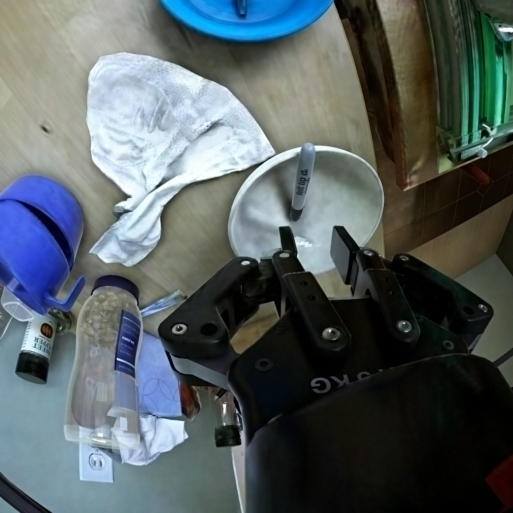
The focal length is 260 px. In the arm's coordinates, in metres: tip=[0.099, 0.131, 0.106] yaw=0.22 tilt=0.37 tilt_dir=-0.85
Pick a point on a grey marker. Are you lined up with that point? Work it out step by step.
Grey marker: at (300, 194)
Spot straight below the gripper: (279, 174)
Offset right in the picture ≈ 0.009 m
Offset up in the picture ≈ 0.000 m
Picture right, in the arm's axes = (cos(yaw), sin(yaw)) = (cos(0.22), sin(0.22)) = (0.976, 0.218)
Picture up, in the arm's axes = (-sin(yaw), cos(yaw)) = (-0.218, 0.976)
Move = offset right · picture right + offset up · picture up = 0.009 · (0.976, 0.218) + 0.000 · (-0.218, 0.976) = (0.009, 0.002) m
New position = tip + move = (0.099, 0.131) + (0.009, 0.002) = (0.108, 0.133) m
Length of the move = √(0.009² + 0.002²) = 0.009 m
Lined up (within 0.02 m)? 0.009 < 0.02, so yes
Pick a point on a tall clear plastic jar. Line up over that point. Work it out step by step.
Tall clear plastic jar: at (110, 318)
Spot straight below the gripper: (279, 174)
Offset right in the picture ≈ -0.191 m
Offset up in the picture ≈ -0.102 m
Picture right, in the arm's axes = (cos(yaw), sin(yaw)) = (cos(0.22), sin(0.22)) = (0.976, 0.218)
Picture up, in the arm's axes = (-sin(yaw), cos(yaw)) = (-0.218, 0.976)
Move = offset right · picture right + offset up · picture up = -0.191 · (0.976, 0.218) + (-0.102) · (-0.218, 0.976) = (-0.164, -0.141) m
New position = tip + move = (0.099, 0.131) + (-0.164, -0.141) = (-0.065, -0.010) m
Length of the move = √((-0.164)² + (-0.141)²) = 0.216 m
Already lined up (within 0.02 m)? 0.216 ≥ 0.02, so no
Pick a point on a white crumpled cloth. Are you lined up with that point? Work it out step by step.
White crumpled cloth: at (185, 118)
Spot straight below the gripper: (279, 174)
Offset right in the picture ≈ -0.073 m
Offset up in the picture ≈ 0.061 m
Picture right, in the arm's axes = (cos(yaw), sin(yaw)) = (cos(0.22), sin(0.22)) = (0.976, 0.218)
Picture up, in the arm's axes = (-sin(yaw), cos(yaw)) = (-0.218, 0.976)
Move = offset right · picture right + offset up · picture up = -0.073 · (0.976, 0.218) + 0.061 · (-0.218, 0.976) = (-0.085, 0.044) m
New position = tip + move = (0.099, 0.131) + (-0.085, 0.044) = (0.014, 0.175) m
Length of the move = √((-0.085)² + 0.044²) = 0.096 m
Lined up (within 0.02 m)? 0.096 ≥ 0.02, so no
